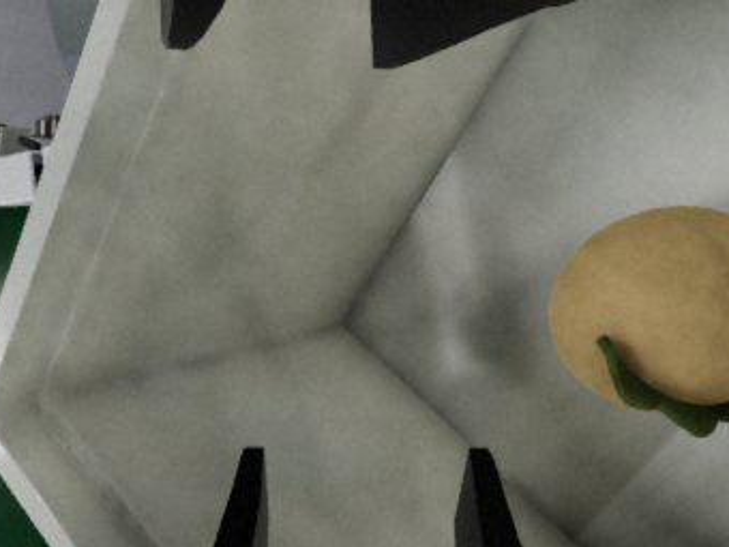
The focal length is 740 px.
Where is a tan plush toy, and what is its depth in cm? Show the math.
Pixel: (614, 324)
Edges: (624, 407), (722, 211)
Size in the image = √((722 − 624)² + (407 − 211)²) = 219 px
Real size ≈ 8.1 cm
Depth = focal length × real size ÷ size in the image = 740 × 8.1 ÷ 219 = 27.4 cm
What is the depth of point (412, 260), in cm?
41.2
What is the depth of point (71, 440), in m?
0.278
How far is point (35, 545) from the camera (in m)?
0.696
